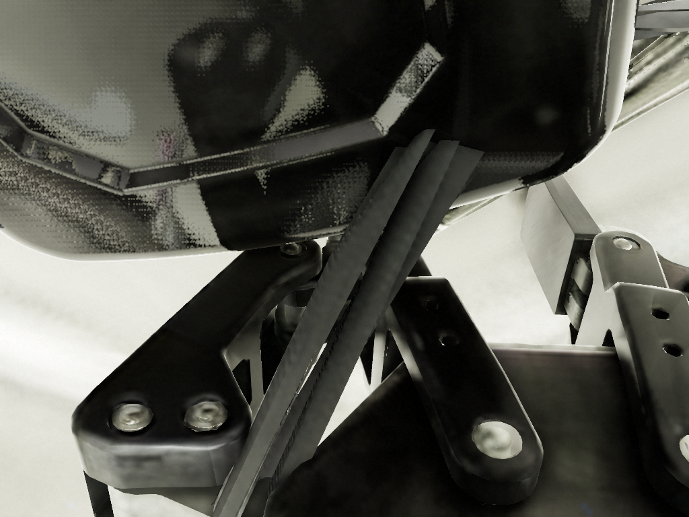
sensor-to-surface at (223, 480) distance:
8.4 cm
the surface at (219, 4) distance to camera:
7.5 cm
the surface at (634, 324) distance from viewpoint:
9.8 cm
